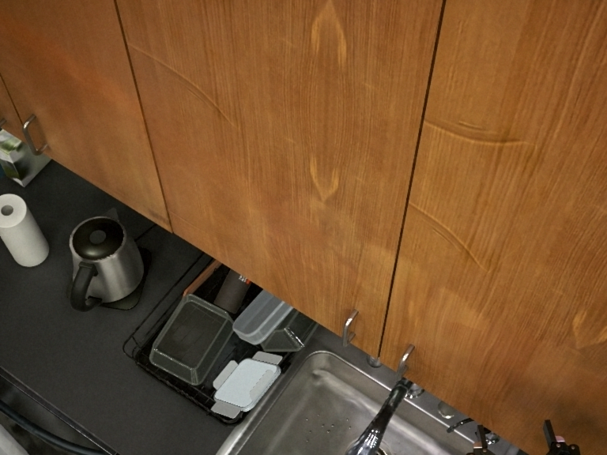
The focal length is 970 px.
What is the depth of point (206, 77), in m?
1.28
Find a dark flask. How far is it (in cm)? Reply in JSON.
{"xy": [230, 293], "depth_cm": 218.7}
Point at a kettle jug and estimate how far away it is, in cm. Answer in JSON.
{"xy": [106, 252], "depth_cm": 211.6}
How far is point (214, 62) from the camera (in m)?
1.24
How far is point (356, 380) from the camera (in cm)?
227.6
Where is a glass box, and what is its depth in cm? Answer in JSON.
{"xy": [198, 319], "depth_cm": 216.9}
